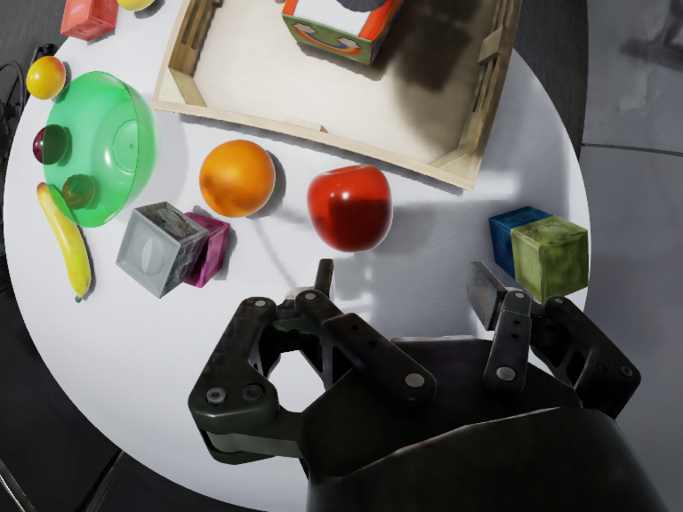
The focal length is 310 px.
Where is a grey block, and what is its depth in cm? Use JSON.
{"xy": [159, 260], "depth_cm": 21.7}
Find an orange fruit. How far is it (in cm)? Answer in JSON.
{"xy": [246, 169], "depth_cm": 23.4}
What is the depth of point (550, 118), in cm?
26.5
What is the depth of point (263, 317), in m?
0.10
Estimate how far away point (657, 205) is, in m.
0.55
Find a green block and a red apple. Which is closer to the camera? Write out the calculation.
Green block: at (565, 245), depth ≈ 20.7 cm
Red apple: at (358, 204), depth ≈ 23.3 cm
Depths: 20.7 < 23.3
Answer: green block
